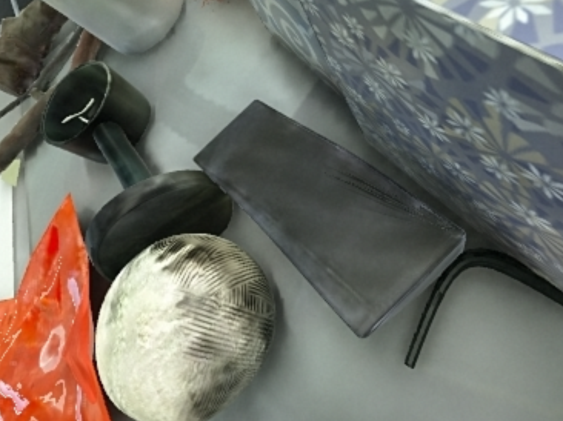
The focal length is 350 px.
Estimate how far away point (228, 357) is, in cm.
13.8
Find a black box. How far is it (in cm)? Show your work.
Position in the image: (311, 185)
Edges: (281, 251), (368, 163)
Apparent size = √((368 − 281)² + (251 − 163)²) = 124 px
Actual size ≈ 5.2 cm
Depth = focal length × actual size ÷ apparent size = 350 × 5.2 ÷ 124 = 14.7 cm
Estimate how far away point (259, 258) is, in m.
0.202
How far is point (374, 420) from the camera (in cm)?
15.5
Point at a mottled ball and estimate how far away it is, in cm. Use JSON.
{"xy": [203, 355], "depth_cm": 13.2}
